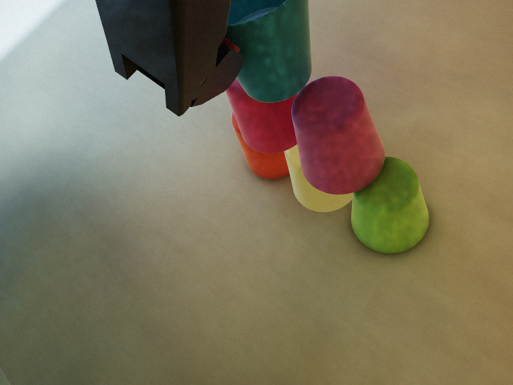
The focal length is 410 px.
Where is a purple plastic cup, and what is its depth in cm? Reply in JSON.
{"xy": [340, 148], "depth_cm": 31.2}
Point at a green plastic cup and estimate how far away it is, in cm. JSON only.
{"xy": [381, 208], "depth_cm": 34.8}
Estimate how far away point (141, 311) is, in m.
0.474
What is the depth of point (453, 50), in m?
0.488
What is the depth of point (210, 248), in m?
0.480
